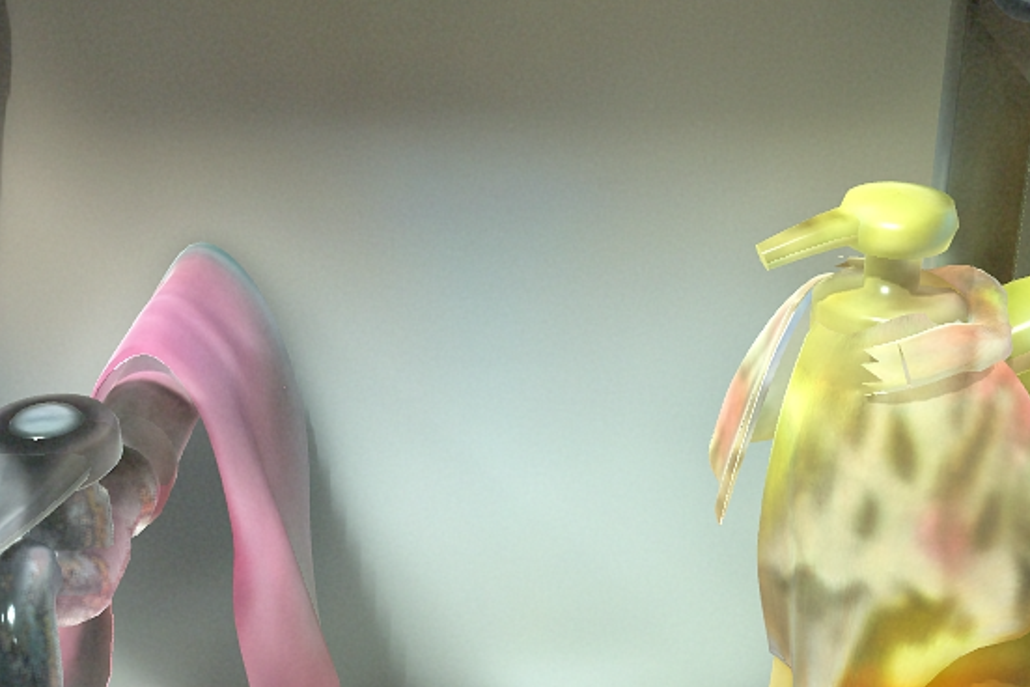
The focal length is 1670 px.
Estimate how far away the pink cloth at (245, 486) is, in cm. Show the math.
Real span ~ 15.6 cm
Edge pixels: (152, 297), (337, 674)
Apparent span = sqrt((337 - 152)**2 + (674 - 297)**2) = 420 px
Distance from the camera = focal length * real span / apparent span = 1670 * 15.6 / 420 = 62.0 cm
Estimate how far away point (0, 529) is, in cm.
39.9
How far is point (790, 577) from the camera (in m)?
0.47
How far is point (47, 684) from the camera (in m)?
0.43
